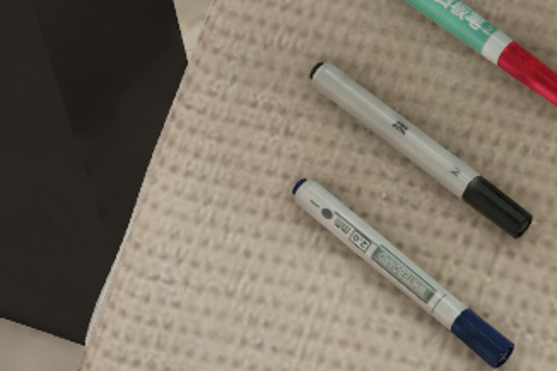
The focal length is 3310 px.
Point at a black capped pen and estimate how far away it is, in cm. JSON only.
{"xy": [448, 166], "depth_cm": 170.3}
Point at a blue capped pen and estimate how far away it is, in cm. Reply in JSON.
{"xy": [359, 231], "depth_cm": 168.6}
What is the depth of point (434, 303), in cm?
166.6
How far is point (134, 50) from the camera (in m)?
2.15
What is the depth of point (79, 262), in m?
2.28
